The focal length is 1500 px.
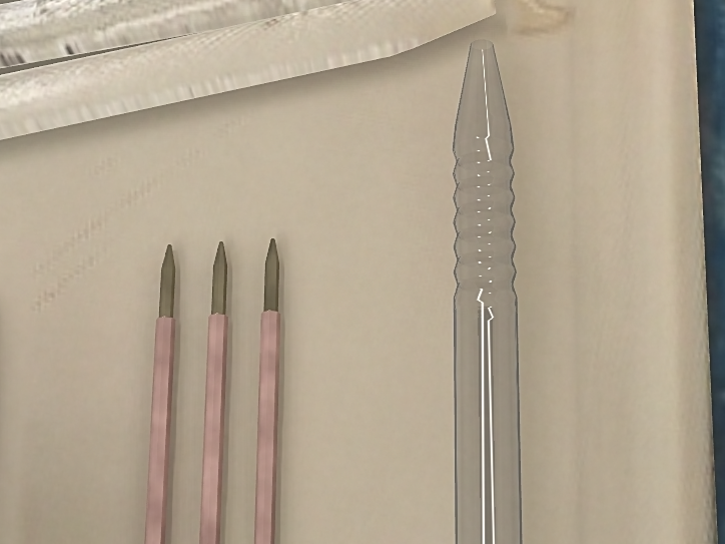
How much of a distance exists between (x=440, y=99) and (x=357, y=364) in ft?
0.149

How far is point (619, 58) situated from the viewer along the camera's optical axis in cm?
23.1

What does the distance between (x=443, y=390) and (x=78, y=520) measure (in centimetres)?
5.7

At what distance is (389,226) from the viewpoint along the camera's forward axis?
234mm

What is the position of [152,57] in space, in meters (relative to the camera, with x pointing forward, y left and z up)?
(0.235, 0.032, 0.033)

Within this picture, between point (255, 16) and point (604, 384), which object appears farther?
point (255, 16)

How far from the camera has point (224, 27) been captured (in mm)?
239

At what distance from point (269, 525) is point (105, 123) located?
0.233ft

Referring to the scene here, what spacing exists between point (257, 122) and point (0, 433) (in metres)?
0.062

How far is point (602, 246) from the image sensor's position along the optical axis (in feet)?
0.742

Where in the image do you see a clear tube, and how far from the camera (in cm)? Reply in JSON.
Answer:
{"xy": [483, 438], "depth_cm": 21.3}

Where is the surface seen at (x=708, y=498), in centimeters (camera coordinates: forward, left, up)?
(20.4, -4.8, -3.1)

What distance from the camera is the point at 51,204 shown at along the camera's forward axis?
0.239m

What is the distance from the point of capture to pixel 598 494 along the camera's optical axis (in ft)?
0.709

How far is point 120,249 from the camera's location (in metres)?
0.236

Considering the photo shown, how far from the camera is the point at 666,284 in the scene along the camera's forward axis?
8.42 inches
